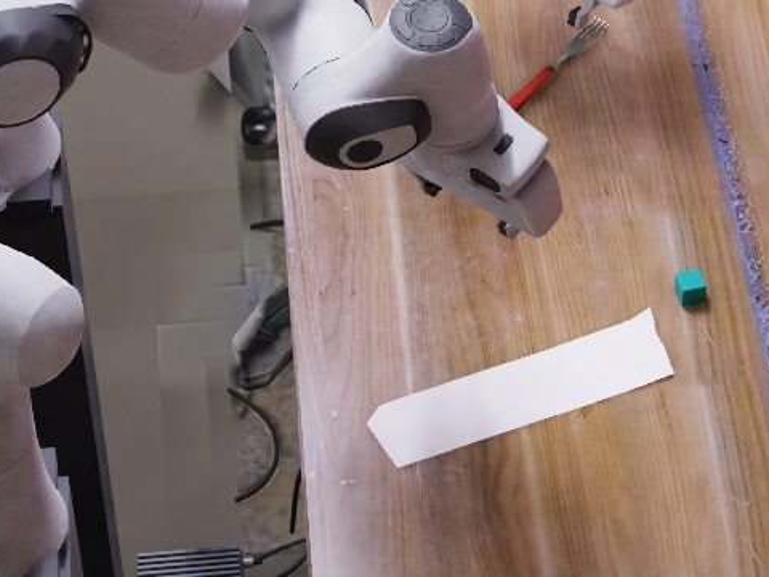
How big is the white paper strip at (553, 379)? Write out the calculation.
Actual span ≈ 30.3 cm
Endpoints: (379, 443), (659, 341)
Apparent span = sqrt((659 - 379)^2 + (443 - 341)^2) = 298 px
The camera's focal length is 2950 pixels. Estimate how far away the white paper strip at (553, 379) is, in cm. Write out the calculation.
Depth = focal length * actual span / apparent span = 2950 * 30.3 / 298 = 299.9 cm
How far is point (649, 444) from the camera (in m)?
2.864
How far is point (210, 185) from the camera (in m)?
4.294
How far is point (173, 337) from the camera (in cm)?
409.8
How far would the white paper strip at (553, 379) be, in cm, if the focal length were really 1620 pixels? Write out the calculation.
Depth = focal length * actual span / apparent span = 1620 * 30.3 / 298 = 164.7 cm
